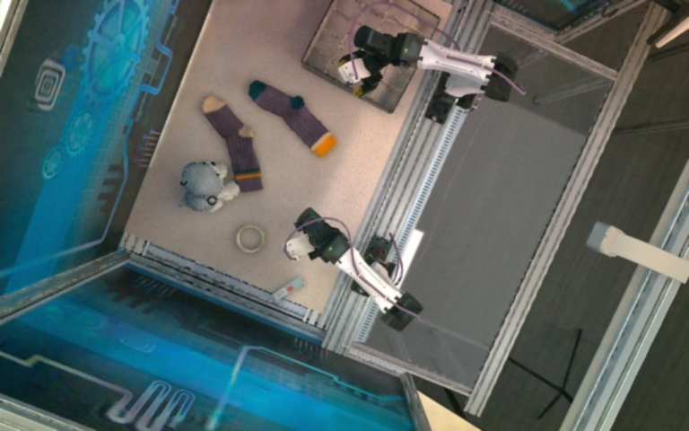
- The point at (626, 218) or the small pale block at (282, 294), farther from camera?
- The point at (626, 218)
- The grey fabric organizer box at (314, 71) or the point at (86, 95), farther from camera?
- The grey fabric organizer box at (314, 71)
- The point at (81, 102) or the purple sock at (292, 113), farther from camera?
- The purple sock at (292, 113)
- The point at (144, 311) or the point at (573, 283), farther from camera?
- The point at (573, 283)
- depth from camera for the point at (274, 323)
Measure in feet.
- About 6.0 feet
